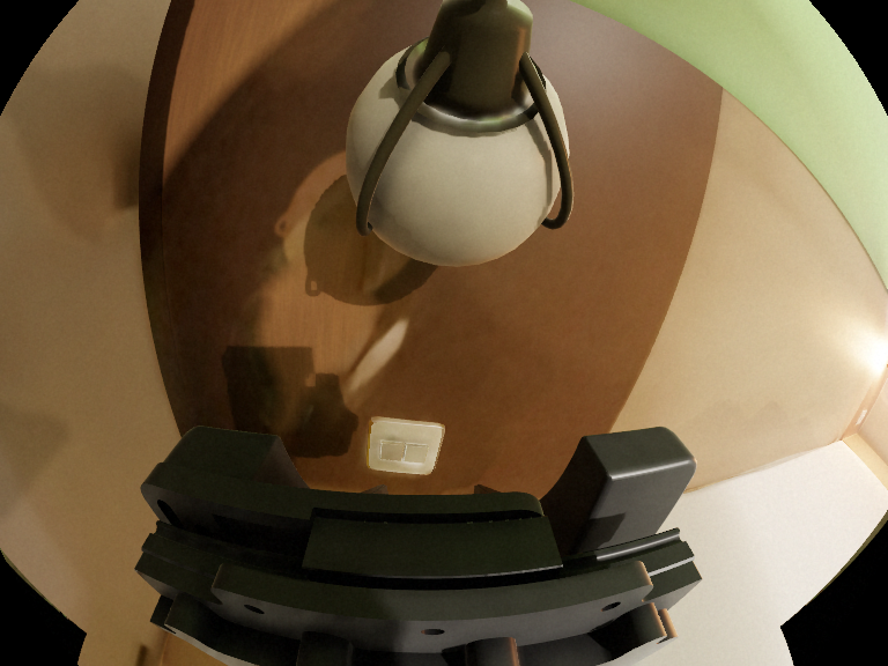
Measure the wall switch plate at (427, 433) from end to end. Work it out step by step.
True span ≈ 8.5 cm
Opposite edges: (367, 442), (440, 450)
Span in the image = √((440 − 367)² + (450 − 442)²) = 73 px
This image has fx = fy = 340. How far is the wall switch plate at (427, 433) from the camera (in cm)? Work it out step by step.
Depth = focal length × true span ÷ span in the image = 340 × 8.5 ÷ 73 = 39.6 cm
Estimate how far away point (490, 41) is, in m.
0.07
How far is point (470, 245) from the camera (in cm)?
14.2
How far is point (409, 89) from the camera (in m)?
0.09
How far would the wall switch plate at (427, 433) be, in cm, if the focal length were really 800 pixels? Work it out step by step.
Depth = focal length × true span ÷ span in the image = 800 × 8.5 ÷ 73 = 93.2 cm
